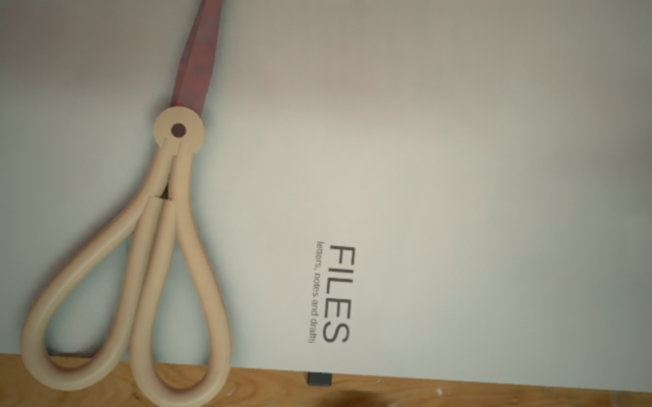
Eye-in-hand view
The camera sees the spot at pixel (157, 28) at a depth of 236 millimeters.
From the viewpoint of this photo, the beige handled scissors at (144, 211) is 221 millimeters away.
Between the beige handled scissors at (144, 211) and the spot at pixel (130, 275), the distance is 25 millimeters.
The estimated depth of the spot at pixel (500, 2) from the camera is 254 millimeters.
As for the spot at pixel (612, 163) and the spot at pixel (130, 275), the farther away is the spot at pixel (612, 163).
